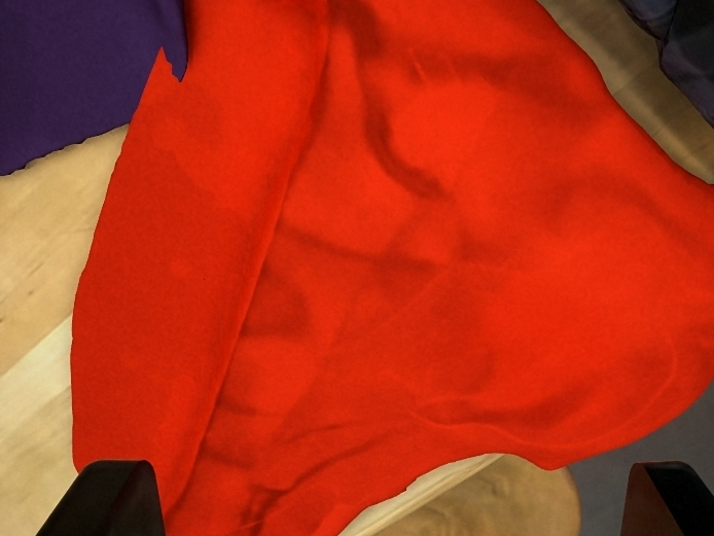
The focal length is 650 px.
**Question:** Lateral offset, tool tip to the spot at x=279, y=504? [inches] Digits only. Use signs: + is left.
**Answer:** 2.5

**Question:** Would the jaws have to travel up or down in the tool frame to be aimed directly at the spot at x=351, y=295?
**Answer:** down

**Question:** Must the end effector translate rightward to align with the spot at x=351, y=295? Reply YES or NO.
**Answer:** NO.

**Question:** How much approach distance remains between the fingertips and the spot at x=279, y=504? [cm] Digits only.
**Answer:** 21.5

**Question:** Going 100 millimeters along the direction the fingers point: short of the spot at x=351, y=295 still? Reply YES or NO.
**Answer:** YES.

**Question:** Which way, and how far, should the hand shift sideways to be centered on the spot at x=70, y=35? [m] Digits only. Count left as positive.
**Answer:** 0.135

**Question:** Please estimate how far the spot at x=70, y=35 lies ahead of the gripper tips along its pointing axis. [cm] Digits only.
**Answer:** 21.6

